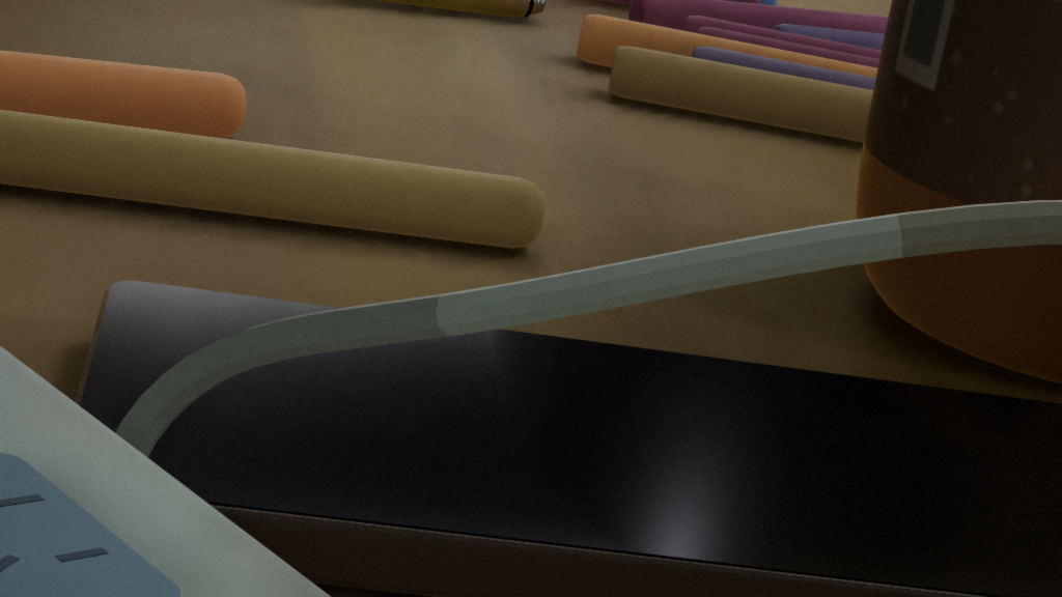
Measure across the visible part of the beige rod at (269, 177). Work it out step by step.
Real span: about 1.3 cm
Opposite edges: (265, 217), (274, 145)
Apparent span = sqrt((274 - 265)^2 + (217 - 145)^2) = 73 px
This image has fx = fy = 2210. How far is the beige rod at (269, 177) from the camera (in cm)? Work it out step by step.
Depth = focal length * real span / apparent span = 2210 * 1.3 / 73 = 39.4 cm
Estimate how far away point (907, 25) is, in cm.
38.8
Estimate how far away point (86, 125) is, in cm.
38.6
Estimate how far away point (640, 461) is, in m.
0.291
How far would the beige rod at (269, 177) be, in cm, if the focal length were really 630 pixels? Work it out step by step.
Depth = focal length * real span / apparent span = 630 * 1.3 / 73 = 11.2 cm
